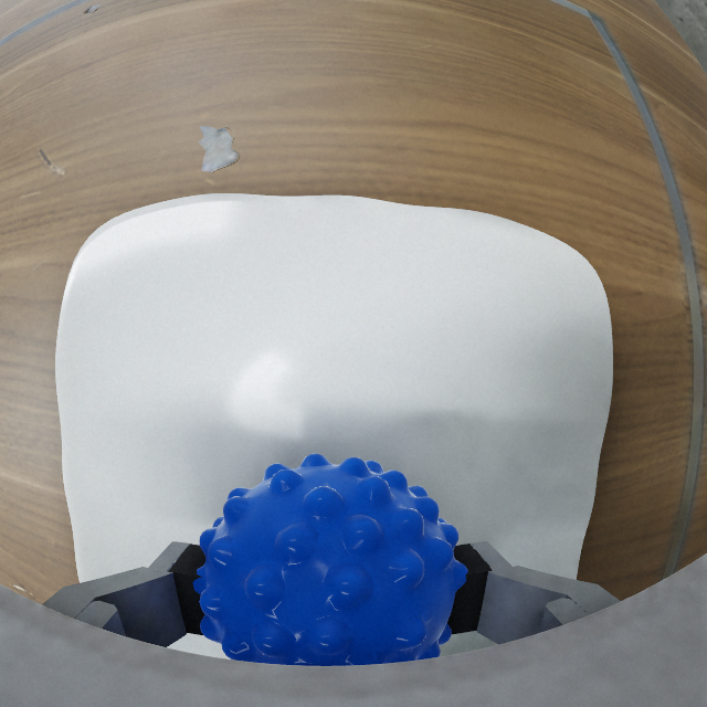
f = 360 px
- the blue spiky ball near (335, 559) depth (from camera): 5.1 cm
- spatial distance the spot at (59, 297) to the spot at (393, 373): 14.8 cm
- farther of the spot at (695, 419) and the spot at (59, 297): The spot at (695, 419)
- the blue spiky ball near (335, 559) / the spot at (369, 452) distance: 7.0 cm
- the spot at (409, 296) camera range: 11.8 cm
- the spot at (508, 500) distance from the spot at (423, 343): 7.0 cm
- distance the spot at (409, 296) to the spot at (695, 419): 19.8 cm
